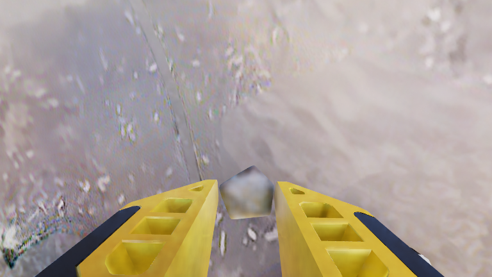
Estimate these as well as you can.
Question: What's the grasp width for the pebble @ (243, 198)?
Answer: 1.0 inches

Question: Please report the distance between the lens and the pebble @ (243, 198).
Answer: 3.8 inches

